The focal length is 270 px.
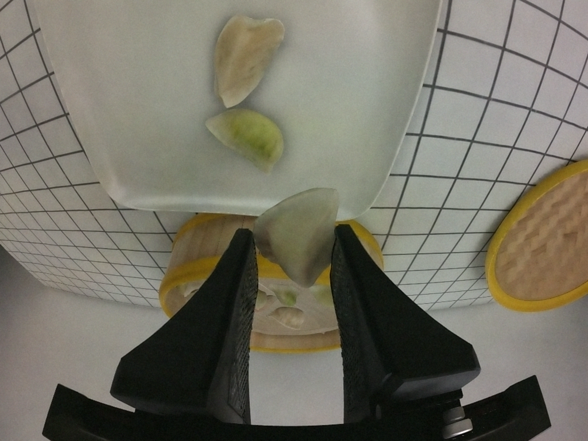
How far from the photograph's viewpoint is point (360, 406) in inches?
2.26

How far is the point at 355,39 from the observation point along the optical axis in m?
0.125

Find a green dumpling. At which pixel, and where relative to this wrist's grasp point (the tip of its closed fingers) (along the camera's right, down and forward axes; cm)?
[265, 152], offset (-1.8, -5.3, 5.3)

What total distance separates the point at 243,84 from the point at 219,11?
46 millimetres

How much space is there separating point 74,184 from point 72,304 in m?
0.437

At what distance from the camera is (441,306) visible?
43.1 cm

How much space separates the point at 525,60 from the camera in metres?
0.117

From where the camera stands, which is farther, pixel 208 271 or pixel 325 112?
pixel 208 271

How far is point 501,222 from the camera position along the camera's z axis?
0.248 meters

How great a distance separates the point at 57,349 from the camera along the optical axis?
0.387m

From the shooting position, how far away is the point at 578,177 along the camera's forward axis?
0.172 metres

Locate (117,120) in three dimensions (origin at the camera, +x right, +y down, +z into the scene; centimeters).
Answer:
(-13.2, -7.4, 16.5)

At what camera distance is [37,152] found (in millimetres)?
184

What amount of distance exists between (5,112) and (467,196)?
462mm

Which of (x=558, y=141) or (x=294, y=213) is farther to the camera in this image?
(x=558, y=141)

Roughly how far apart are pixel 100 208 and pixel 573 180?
0.516 m

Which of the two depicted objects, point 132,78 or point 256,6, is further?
point 132,78

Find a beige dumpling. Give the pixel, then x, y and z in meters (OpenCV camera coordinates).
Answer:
(297, 317), at (0.004, 0.126, 0.341)

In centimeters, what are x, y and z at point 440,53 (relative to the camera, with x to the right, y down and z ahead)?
(9.1, -10.4, 12.9)
